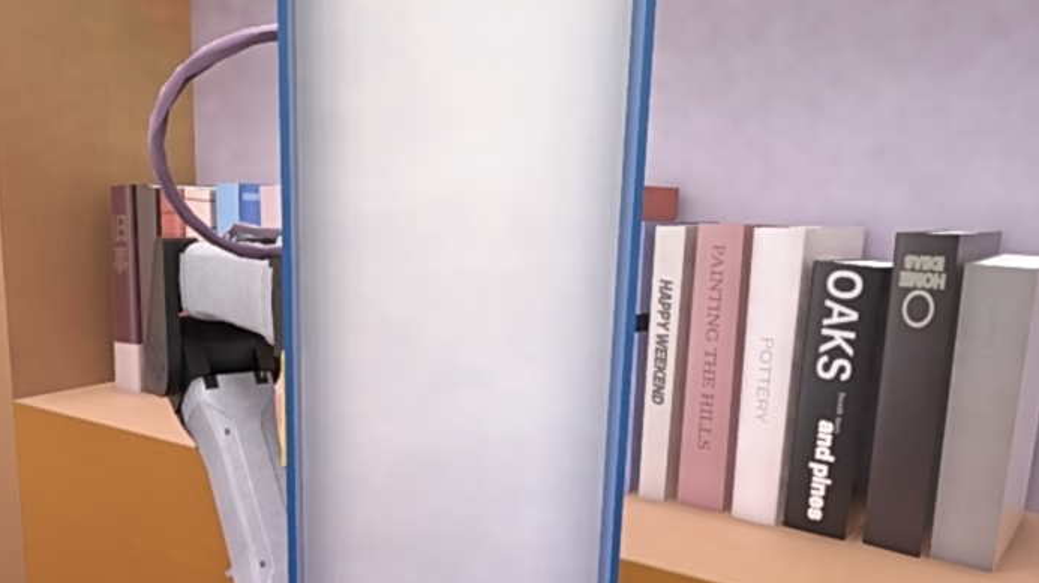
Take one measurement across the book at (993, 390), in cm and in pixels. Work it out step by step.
Actual size: about 22.4 cm
Endpoints: (964, 566), (1016, 254)
Apparent size = sqrt((1016 - 964)^2 + (566 - 254)^2) = 316 px
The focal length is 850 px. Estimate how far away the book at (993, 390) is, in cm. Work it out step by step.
Depth = focal length * actual size / apparent size = 850 * 22.4 / 316 = 60.3 cm
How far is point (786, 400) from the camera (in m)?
0.667
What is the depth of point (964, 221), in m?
0.725
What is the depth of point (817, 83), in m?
0.772
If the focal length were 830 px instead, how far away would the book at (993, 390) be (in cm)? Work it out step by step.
Depth = focal length * actual size / apparent size = 830 * 22.4 / 316 = 58.8 cm
